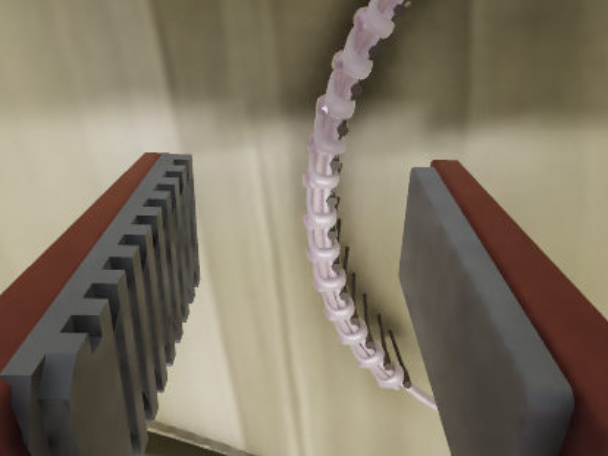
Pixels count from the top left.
From the camera, how far is the pink beaded headband at (x=386, y=2)? I need it in cm.
Answer:
7.6 centimeters
For this image, determine the depth of pixel (x=363, y=35). I need it in cm.
Answer:
7.8 centimeters
What distance is pixel (x=416, y=170) from the camera at? I need it in cm.
Answer:
6.7 centimeters
How far into the scene is pixel (x=463, y=232), counting from the camera? I need it in cm.
Answer:
5.3 centimeters
Pixel (x=416, y=170) from the pink beaded headband at (x=386, y=2), distance? I need it in cm.
Answer:
2.9 centimeters
Which is the far one, pixel (x=414, y=386) or pixel (x=464, y=264)?
Answer:
pixel (x=414, y=386)
Where along the depth axis is pixel (x=605, y=405), counting from the camera? I need it in cm.
Answer:
3.2 centimeters
